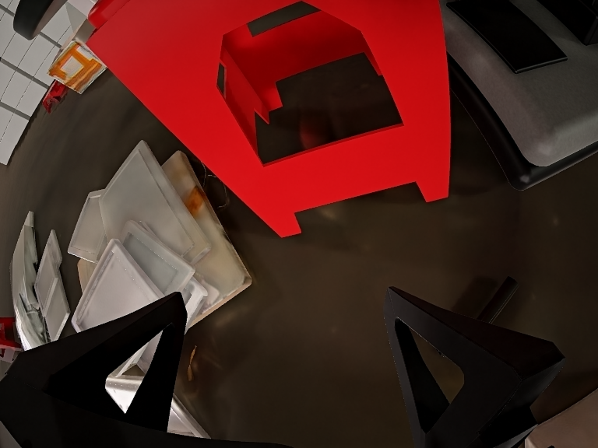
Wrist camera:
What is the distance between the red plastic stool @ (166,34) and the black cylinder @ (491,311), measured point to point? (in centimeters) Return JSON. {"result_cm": 54.5}
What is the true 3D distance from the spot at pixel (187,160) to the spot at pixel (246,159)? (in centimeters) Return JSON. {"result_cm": 47.7}
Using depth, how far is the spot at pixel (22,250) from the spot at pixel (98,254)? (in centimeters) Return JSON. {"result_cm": 111.1}
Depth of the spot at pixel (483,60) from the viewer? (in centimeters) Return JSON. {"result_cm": 31.4}
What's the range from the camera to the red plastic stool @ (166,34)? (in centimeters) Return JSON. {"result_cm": 14.6}
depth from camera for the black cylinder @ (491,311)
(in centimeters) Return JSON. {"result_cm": 36.3}
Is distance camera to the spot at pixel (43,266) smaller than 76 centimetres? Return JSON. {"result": false}
